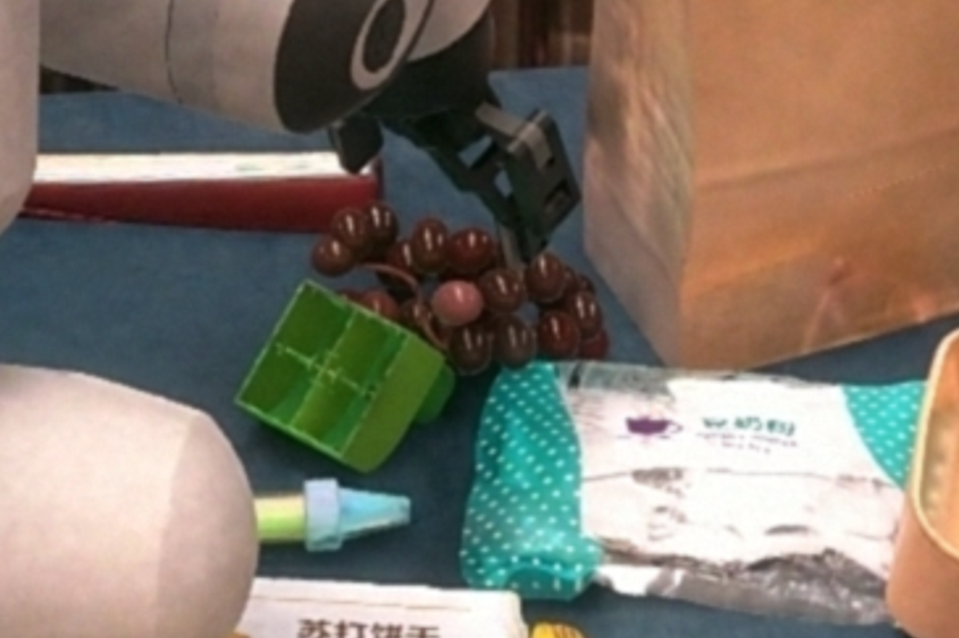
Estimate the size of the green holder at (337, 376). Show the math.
Physical size ≈ 7.7 cm
Edge pixels: (271, 340), (423, 422)
Size in the image = √((423 − 271)² + (422 − 340)²) = 173 px
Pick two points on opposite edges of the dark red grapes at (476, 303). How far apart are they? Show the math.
Physical size ≈ 14.0 cm
Edge pixels: (313, 249), (609, 348)
Size in the image = √((609 − 313)² + (348 − 249)²) = 312 px
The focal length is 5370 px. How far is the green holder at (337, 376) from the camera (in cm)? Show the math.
Depth = focal length × physical size / size in the image = 5370 × 7.7 / 173 = 239.0 cm
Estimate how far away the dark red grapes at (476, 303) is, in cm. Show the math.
Depth = focal length × physical size / size in the image = 5370 × 14.0 / 312 = 241.0 cm
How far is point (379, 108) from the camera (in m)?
2.199
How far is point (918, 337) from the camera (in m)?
2.430
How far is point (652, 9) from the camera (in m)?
2.337
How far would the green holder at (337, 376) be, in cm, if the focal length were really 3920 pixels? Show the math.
Depth = focal length × physical size / size in the image = 3920 × 7.7 / 173 = 174.5 cm
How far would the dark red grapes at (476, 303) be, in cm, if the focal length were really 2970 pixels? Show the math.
Depth = focal length × physical size / size in the image = 2970 × 14.0 / 312 = 133.3 cm
